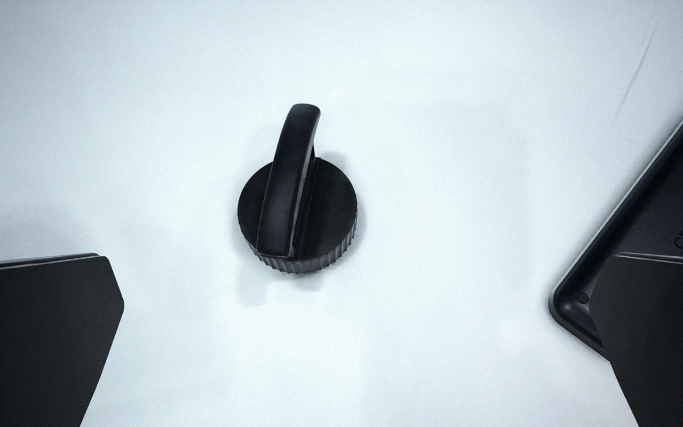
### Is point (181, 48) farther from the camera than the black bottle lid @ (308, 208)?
yes

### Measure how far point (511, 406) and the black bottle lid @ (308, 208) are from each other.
15.1 cm

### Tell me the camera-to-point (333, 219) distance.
33.6 cm

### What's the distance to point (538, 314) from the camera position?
32.8 cm

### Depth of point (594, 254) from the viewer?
32.7 cm

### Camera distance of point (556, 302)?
32.1 cm

